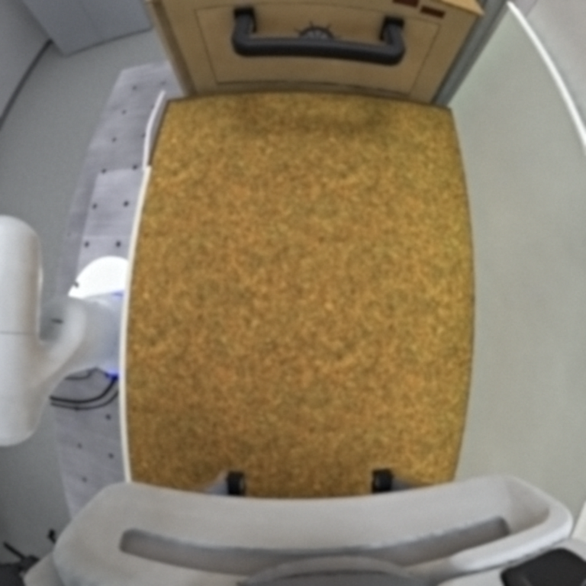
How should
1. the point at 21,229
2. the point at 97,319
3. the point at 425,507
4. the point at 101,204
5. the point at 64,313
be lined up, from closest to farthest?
the point at 425,507, the point at 21,229, the point at 64,313, the point at 97,319, the point at 101,204

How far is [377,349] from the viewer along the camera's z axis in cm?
36.1

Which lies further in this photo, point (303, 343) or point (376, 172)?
point (376, 172)

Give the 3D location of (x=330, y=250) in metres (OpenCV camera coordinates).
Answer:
(0.047, -0.053, 0.376)

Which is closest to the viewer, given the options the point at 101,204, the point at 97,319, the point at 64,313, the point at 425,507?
the point at 425,507

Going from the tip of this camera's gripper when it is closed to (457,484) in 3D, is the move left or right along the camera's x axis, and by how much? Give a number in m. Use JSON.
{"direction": "right", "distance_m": 0.068}

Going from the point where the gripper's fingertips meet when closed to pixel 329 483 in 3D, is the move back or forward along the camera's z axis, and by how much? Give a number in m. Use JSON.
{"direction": "forward", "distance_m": 0.178}

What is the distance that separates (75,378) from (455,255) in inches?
30.69

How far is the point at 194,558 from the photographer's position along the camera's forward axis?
0.231ft

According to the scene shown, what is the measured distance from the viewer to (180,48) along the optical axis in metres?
0.324

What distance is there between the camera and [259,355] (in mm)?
361

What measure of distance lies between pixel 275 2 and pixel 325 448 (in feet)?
1.879

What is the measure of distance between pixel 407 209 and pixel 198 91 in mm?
401

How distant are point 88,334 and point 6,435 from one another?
0.179 m

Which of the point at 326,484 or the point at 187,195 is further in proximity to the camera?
the point at 187,195

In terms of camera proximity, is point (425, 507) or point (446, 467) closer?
point (425, 507)

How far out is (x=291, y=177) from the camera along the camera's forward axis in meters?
0.389

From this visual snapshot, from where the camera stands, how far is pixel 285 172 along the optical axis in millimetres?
390

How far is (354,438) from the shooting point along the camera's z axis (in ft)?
1.138

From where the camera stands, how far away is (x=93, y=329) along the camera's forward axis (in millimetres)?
349

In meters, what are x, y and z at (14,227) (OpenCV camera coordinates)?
(-0.287, -0.067, 0.211)

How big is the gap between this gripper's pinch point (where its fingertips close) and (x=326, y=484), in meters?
0.226

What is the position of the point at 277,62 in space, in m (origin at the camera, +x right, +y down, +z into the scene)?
(-0.024, -0.350, 0.365)

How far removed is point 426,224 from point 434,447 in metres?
0.306

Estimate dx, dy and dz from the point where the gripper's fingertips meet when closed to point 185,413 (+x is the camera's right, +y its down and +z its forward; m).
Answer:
(-0.148, 0.039, 0.191)

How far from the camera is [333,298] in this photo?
0.368m

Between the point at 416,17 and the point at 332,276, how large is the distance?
37.3 cm
